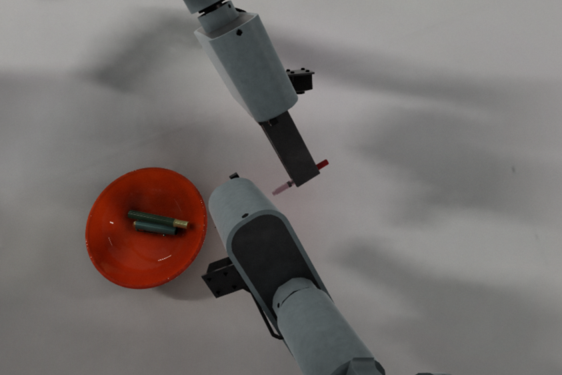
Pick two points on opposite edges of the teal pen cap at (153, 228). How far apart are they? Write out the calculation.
Physical size: about 5.8 cm
Opposite edges: (132, 225), (177, 232)
Apparent size = sqrt((177 - 132)^2 + (232 - 225)^2) = 46 px
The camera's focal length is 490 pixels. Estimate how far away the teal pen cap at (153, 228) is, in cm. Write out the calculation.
Depth = focal length * physical size / apparent size = 490 * 5.8 / 46 = 61.8 cm
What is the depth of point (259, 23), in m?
0.409
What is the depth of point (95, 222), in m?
0.623
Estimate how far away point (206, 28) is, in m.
0.458
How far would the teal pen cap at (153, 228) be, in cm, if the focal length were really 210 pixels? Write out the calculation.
Depth = focal length * physical size / apparent size = 210 * 5.8 / 46 = 26.5 cm
